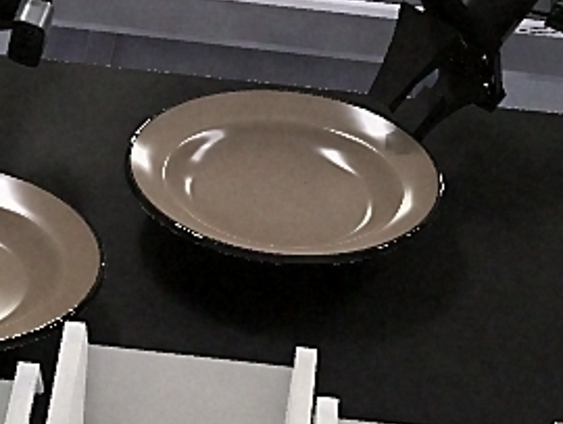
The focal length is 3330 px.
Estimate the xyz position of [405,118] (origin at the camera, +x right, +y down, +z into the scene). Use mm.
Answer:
(92, -70, 2467)

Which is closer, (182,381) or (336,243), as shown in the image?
(182,381)

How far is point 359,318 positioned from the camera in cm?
232.9

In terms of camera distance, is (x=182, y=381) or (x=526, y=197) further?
(x=526, y=197)

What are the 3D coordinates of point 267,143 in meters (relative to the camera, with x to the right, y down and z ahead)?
(-0.010, -0.051, 2.451)

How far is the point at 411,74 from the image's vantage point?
2.418 m

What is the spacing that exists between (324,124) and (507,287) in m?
0.192

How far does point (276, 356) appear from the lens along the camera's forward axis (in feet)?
7.481

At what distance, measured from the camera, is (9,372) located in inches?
87.93

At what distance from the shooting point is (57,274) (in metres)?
2.262

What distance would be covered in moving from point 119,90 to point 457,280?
0.339 meters

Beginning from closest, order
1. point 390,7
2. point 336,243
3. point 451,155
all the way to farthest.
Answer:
1. point 336,243
2. point 451,155
3. point 390,7

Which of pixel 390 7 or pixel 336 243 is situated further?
pixel 390 7

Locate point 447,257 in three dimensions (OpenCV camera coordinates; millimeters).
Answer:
(119, 33, 2405)

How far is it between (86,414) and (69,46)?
2.459ft

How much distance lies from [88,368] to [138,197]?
0.722 feet

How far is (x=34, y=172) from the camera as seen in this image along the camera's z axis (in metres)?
2.449

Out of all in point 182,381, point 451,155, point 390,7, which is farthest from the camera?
point 390,7

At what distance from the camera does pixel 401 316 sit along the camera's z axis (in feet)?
7.664

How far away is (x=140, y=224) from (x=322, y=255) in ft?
0.569

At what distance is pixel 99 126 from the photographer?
8.245ft

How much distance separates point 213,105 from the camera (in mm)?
2455

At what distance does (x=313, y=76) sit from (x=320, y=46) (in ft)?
0.322
